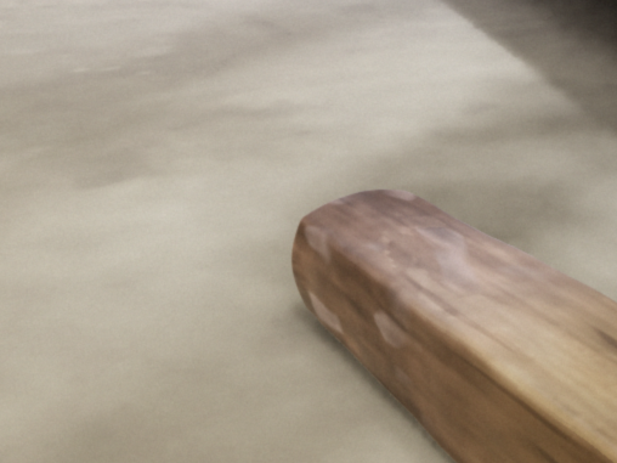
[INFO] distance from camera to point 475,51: 53 centimeters.
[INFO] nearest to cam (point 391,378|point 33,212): Point 391,378.
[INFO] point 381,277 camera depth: 23 centimeters.
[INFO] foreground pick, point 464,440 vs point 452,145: Point 464,440.
